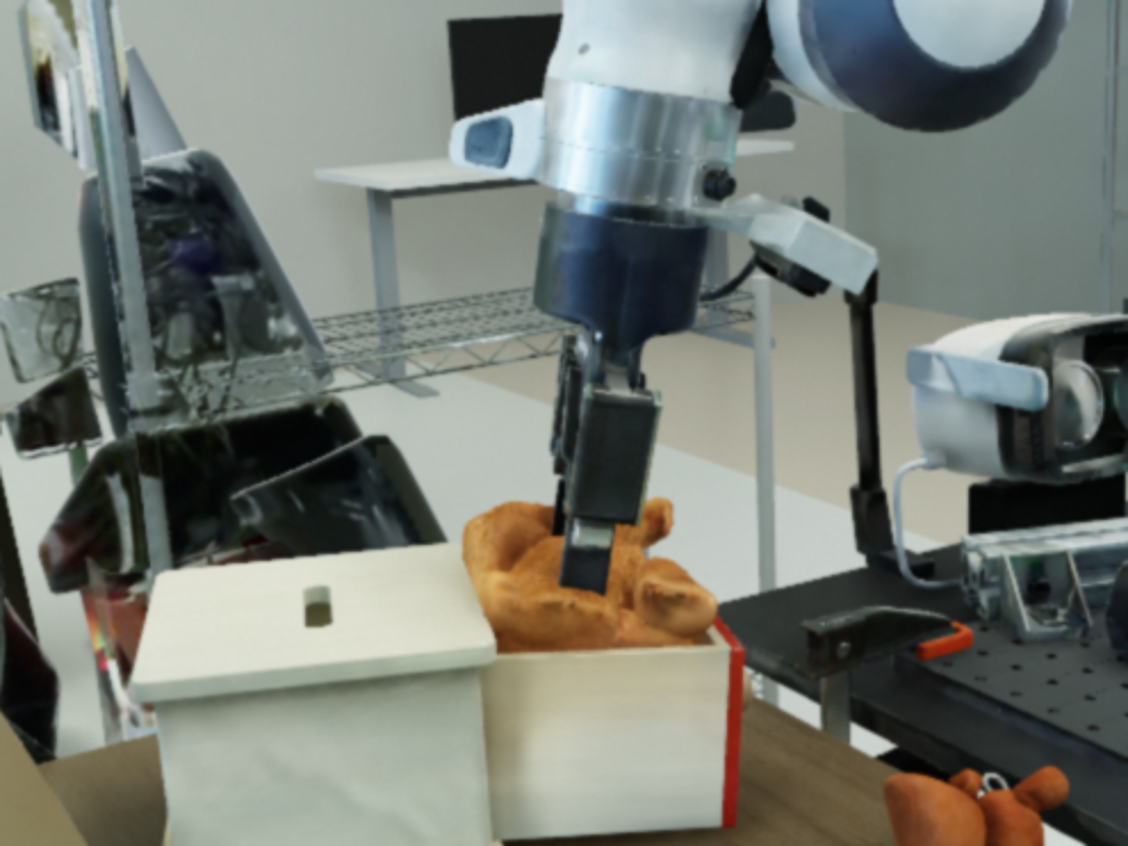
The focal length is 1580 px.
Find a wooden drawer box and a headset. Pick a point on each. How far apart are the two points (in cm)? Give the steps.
Wooden drawer box: at (320, 787), depth ≈ 67.4 cm
Headset: at (981, 379), depth ≈ 91.7 cm
Offset across the image ≈ 39.2 cm
Depth offset = 91.7 − 67.4 = 24.3 cm
Straight-line distance = √(offset across the image² + depth offset²) = √(39.2² + 24.3²) = 46.1 cm
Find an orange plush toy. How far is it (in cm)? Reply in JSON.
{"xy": [1001, 833], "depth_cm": 65.7}
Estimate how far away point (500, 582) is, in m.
0.693
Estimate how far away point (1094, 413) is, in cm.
95.1
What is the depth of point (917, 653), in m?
0.846
